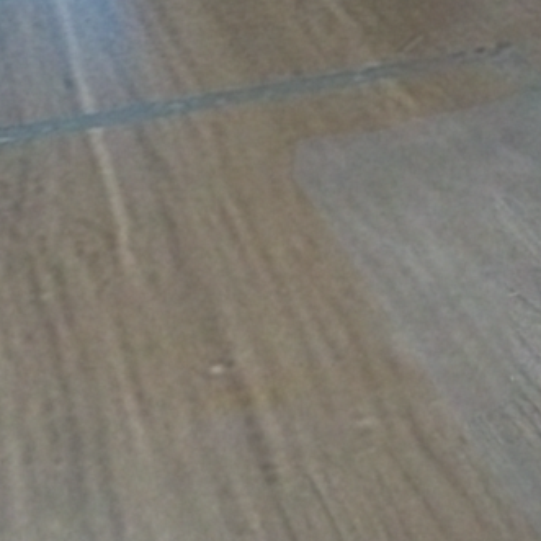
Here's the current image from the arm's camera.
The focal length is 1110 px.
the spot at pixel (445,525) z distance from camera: 14.0 in
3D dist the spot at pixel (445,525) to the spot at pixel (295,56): 15.8 in
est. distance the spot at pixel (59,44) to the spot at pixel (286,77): 6.3 in
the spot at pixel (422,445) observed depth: 15.3 in
